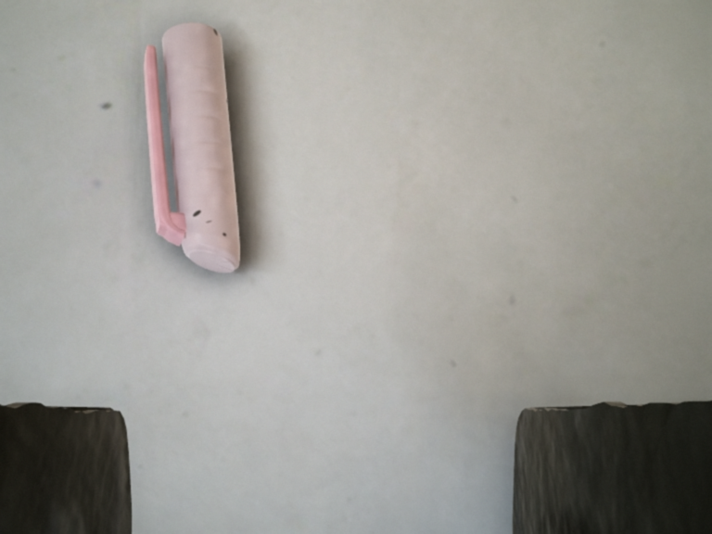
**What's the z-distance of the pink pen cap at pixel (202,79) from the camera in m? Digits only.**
0.161

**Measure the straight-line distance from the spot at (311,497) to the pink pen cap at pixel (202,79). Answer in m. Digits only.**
0.091

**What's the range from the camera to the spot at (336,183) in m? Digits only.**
0.170

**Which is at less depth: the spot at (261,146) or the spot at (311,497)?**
spot at (311,497)

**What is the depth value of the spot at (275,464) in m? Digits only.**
0.151

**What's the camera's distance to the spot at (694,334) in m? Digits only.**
0.161

